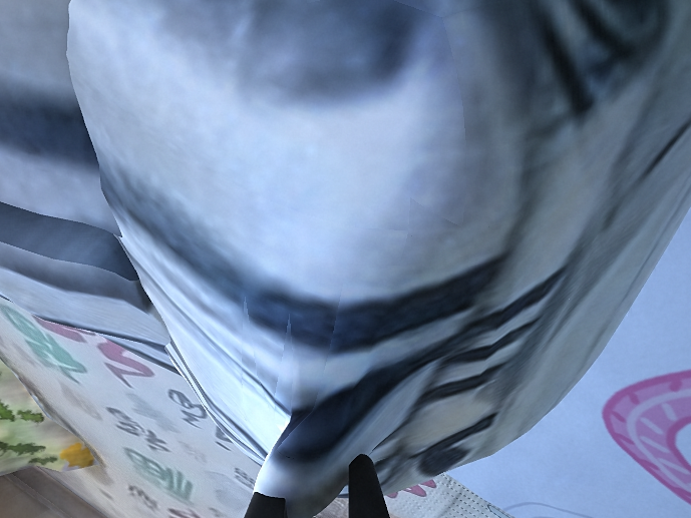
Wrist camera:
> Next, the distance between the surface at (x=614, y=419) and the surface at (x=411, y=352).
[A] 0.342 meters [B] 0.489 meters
A
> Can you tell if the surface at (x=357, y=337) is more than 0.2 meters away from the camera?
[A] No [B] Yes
A
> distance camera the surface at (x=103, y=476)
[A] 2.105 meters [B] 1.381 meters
B
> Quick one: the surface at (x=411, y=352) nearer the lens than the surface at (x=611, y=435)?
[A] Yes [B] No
A
